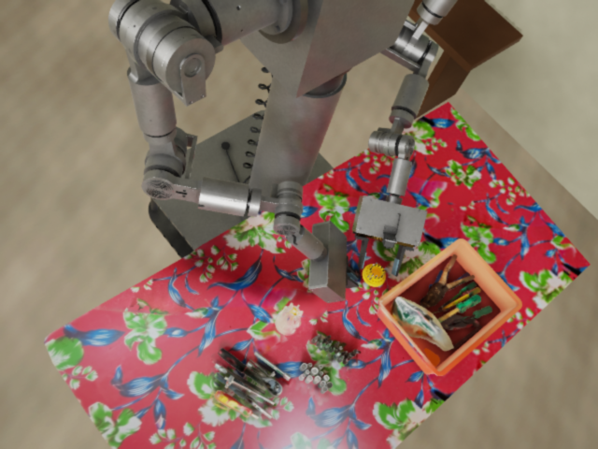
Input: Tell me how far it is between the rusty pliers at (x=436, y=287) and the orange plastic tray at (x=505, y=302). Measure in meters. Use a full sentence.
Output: The orange plastic tray at (x=505, y=302) lies at a distance from the rusty pliers at (x=436, y=287) of about 0.16 meters.
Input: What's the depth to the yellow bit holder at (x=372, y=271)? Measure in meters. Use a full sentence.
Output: The yellow bit holder at (x=372, y=271) appears at a camera distance of 1.33 meters.
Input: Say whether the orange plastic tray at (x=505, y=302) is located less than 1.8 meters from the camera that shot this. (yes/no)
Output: Yes.
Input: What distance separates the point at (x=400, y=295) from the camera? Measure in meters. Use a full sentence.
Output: Along the camera's viewing axis, the point at (x=400, y=295) is 1.32 meters out.
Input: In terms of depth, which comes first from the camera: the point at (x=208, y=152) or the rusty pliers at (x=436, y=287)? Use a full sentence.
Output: From the camera's viewpoint, the closer of the point at (x=208, y=152) and the rusty pliers at (x=436, y=287) is the rusty pliers at (x=436, y=287).
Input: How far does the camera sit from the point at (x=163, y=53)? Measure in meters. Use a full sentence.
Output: From where the picture was taken, the point at (x=163, y=53) is about 0.77 meters away.
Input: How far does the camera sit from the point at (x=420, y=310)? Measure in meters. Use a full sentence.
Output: In camera coordinates, the point at (x=420, y=310) has a depth of 1.24 meters.
